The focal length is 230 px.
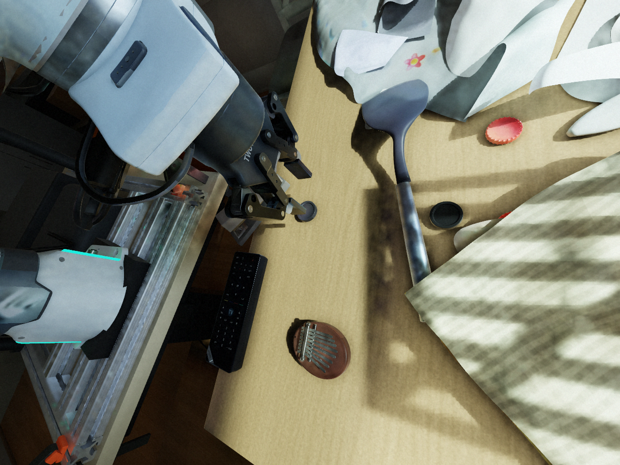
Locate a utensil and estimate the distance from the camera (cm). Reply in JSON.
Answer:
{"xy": [402, 112], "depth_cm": 28.8}

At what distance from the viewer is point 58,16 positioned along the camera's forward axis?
0.300 ft

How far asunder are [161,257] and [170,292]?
71mm

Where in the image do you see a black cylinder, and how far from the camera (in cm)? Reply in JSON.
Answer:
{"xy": [450, 219], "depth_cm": 25.1}

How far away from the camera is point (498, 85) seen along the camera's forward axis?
0.820ft

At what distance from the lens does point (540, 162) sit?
23.4cm

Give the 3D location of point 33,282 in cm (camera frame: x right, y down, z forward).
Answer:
(-37.6, 6.8, 31.2)

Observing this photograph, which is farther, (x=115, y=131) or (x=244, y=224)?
(x=244, y=224)

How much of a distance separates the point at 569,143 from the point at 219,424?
1.712 feet

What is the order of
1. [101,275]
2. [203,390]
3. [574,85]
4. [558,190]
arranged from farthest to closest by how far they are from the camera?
[203,390], [101,275], [574,85], [558,190]

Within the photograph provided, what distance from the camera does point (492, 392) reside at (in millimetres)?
180

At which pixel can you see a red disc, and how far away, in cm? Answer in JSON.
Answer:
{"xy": [501, 134], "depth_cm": 25.3}

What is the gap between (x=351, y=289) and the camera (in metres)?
0.28

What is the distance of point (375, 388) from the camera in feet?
0.79

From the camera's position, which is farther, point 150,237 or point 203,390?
point 203,390

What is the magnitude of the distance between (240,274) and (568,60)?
16.57 inches

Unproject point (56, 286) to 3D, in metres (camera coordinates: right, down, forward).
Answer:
(-0.367, 0.078, 0.333)

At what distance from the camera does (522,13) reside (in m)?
0.26

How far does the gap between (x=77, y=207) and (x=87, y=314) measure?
0.846 feet

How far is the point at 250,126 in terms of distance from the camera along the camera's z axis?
172mm
